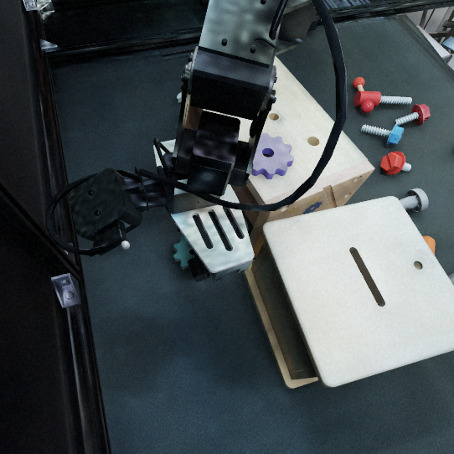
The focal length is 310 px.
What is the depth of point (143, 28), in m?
0.621
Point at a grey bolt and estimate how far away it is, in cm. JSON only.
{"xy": [420, 203], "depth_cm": 42.1}
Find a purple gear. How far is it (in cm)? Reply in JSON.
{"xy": [282, 150], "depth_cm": 31.0}
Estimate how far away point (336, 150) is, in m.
0.325
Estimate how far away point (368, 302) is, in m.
0.267
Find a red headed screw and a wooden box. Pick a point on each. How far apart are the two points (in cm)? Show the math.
Red headed screw: pixel (399, 159), depth ≈ 45.2 cm
Wooden box: pixel (360, 317), depth ≈ 26.1 cm
Gap in the image plane ≈ 24.1 cm
Depth gap = 45.2 - 26.1 = 19.1 cm
Straight-line distance = √(gap in the image plane² + depth gap²) = √(24.1² + 19.1²) = 30.8 cm
